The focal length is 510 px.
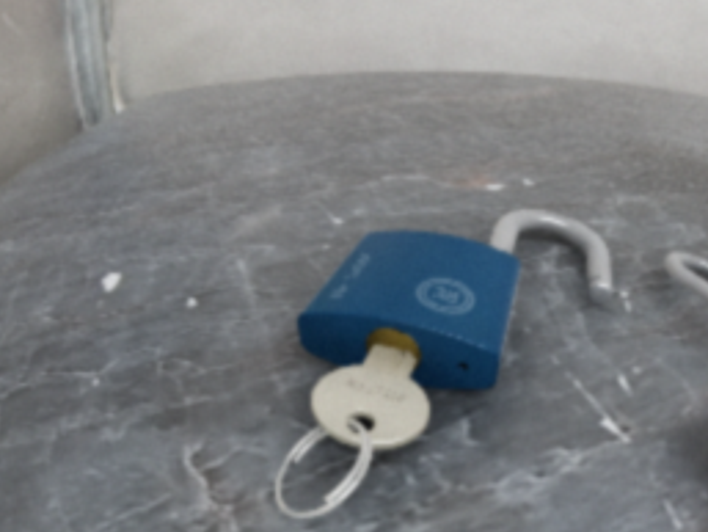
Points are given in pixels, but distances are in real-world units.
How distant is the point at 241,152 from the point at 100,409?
0.158 m

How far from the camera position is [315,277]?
0.131 meters

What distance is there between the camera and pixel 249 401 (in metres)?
0.094

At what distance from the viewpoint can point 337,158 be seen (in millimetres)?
212

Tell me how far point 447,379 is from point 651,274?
7.3cm

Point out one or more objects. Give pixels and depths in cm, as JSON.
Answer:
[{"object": "blue padlock", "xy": [464, 343], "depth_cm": 8.2}]

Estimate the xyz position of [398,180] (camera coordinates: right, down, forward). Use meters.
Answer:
(0.016, -0.031, 0.185)

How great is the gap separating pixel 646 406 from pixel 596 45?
0.416m

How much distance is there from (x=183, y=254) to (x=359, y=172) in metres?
0.078

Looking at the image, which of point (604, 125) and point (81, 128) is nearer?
point (604, 125)

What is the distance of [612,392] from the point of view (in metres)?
0.085

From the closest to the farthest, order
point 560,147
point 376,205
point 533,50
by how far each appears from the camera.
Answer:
point 376,205 → point 560,147 → point 533,50

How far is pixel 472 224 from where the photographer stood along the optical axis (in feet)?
0.491

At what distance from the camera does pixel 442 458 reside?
0.078m

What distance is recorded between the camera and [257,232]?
0.512ft

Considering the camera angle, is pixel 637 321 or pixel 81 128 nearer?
pixel 637 321

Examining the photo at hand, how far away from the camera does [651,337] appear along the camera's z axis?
97mm

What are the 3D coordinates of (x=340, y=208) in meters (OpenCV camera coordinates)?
(-0.005, -0.019, 0.167)
